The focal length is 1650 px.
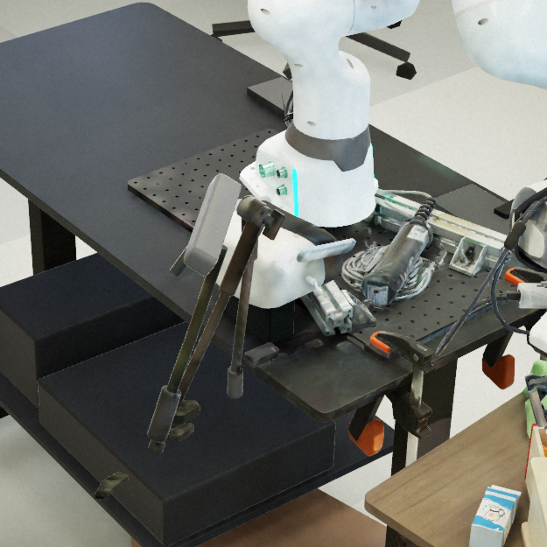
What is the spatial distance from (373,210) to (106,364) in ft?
2.407

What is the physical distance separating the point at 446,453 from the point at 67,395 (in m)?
0.950

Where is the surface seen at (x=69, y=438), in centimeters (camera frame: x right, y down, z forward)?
(-35.9, 29.1, 290.4)

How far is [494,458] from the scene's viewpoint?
2.152 meters

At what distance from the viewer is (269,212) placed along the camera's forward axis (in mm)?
2084

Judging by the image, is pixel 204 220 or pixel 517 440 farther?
pixel 517 440

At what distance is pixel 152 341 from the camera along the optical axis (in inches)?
119.94

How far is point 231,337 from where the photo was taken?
89.87 inches

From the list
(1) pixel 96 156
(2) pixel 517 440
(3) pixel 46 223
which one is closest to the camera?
(2) pixel 517 440

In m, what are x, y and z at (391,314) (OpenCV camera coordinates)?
(0.166, 0.058, 2.319)

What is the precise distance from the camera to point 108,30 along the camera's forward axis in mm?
3119

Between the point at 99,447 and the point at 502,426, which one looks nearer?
the point at 502,426

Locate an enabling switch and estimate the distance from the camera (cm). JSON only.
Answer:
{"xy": [379, 269], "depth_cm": 232.5}

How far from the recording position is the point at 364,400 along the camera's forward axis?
2.182 metres

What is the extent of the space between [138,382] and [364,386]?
2.718ft

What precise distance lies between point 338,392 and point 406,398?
0.395 ft

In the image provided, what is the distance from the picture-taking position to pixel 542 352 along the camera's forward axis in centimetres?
239.3

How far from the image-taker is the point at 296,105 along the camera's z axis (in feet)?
7.786
